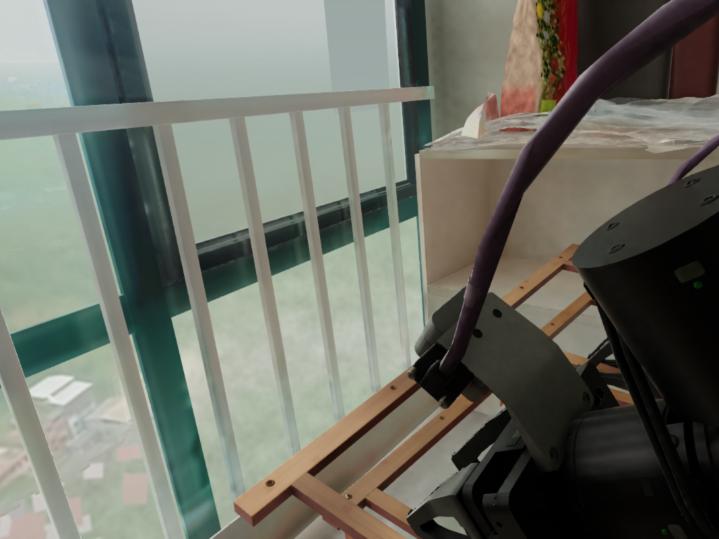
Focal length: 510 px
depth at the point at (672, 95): 91.9 cm.
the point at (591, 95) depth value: 10.6 cm.
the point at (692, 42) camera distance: 87.5 cm.
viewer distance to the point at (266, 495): 35.2 cm.
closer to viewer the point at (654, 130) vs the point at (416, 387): The point at (416, 387).
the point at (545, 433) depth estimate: 20.1 cm.
